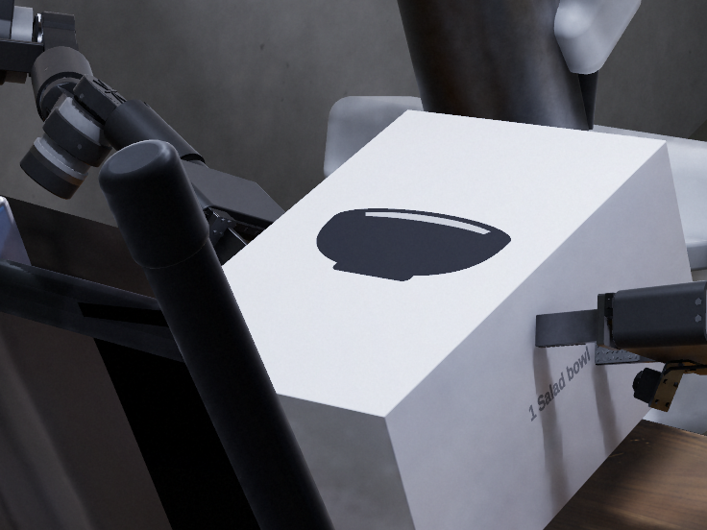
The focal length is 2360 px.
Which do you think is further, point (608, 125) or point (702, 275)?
point (608, 125)

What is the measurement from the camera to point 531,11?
224.3 centimetres

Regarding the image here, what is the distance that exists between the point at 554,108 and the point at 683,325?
0.696 meters

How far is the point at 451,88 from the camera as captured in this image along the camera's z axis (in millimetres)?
2284

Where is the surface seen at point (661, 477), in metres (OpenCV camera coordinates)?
(0.252, 0.174, 1.929)

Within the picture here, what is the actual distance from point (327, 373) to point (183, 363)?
915mm

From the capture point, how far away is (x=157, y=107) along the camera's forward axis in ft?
9.938

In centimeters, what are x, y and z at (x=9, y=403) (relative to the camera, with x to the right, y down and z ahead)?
(-13.2, 5.3, 90.2)

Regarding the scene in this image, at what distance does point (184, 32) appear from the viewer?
3046 mm

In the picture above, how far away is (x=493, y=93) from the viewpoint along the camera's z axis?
2.273m

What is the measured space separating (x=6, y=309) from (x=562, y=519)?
1.178 m

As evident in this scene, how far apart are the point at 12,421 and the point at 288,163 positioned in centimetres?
234.3

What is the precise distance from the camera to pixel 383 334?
1.701 m

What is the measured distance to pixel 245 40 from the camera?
10.293ft

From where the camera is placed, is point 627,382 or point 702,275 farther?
point 702,275

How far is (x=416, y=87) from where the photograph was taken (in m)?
3.435

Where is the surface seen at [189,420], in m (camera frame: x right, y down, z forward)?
(-0.054, 0.051, 0.779)

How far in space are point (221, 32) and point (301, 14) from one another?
158 millimetres

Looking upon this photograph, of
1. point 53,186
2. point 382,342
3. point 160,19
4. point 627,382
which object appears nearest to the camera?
point 382,342

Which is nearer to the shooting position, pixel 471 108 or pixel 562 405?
pixel 562 405

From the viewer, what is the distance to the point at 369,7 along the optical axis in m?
3.324

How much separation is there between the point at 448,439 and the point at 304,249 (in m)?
0.240

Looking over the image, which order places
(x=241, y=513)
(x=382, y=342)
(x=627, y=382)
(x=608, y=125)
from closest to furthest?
(x=241, y=513) < (x=382, y=342) < (x=627, y=382) < (x=608, y=125)
